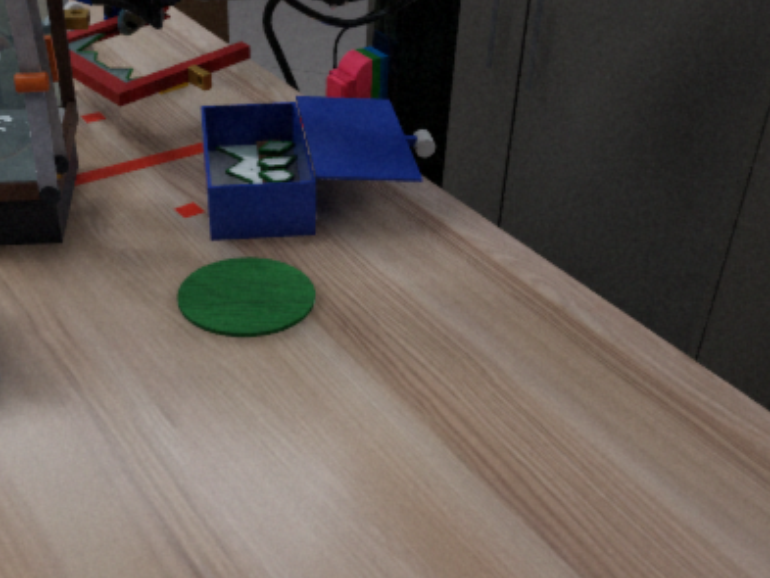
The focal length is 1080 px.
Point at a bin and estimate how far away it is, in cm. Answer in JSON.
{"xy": [257, 208], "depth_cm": 86.5}
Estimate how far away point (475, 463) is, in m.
0.671
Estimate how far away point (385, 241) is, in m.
0.879
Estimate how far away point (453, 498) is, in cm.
64.6
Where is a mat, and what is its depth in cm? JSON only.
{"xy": [255, 298], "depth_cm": 80.7}
